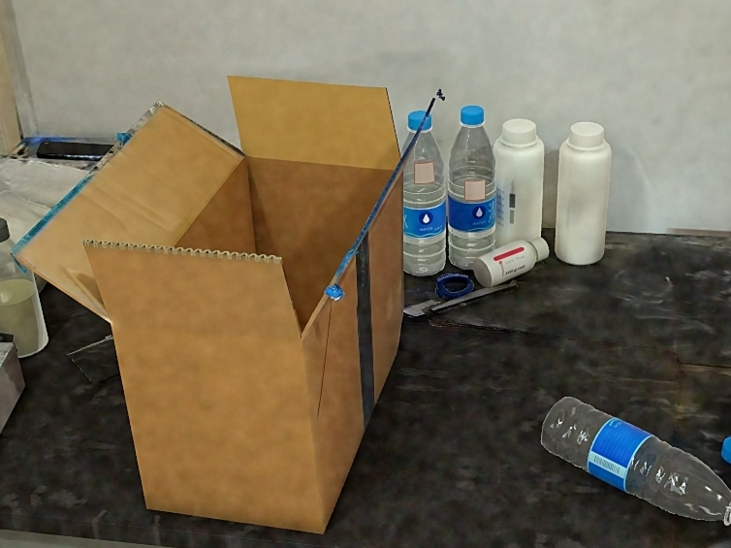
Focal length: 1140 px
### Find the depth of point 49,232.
1.08 m

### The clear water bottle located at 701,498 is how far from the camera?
1.08 m

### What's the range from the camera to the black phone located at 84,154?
1.60 m

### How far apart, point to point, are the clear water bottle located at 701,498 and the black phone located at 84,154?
0.96 m

